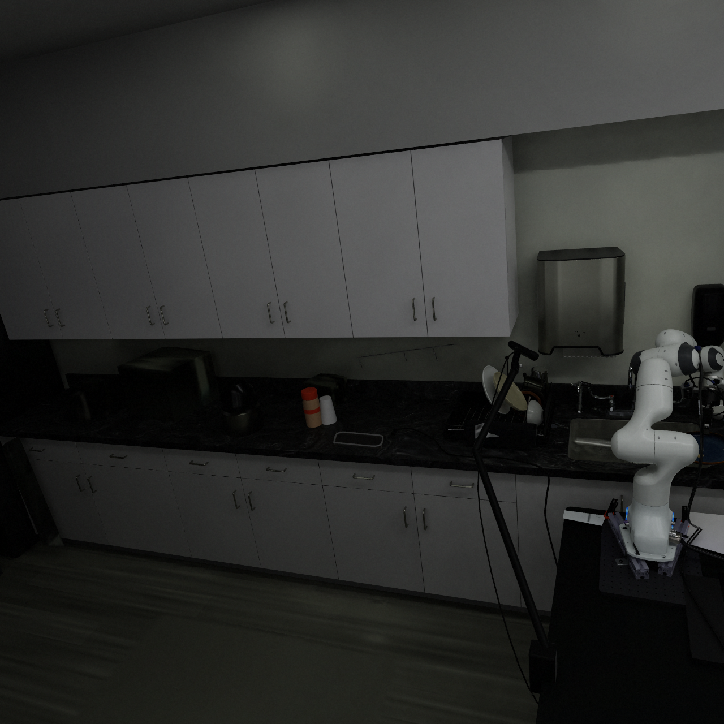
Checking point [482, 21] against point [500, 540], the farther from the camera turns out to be point [500, 540].
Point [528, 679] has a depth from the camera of 2.52 meters.
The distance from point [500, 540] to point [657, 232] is 1.48 meters.
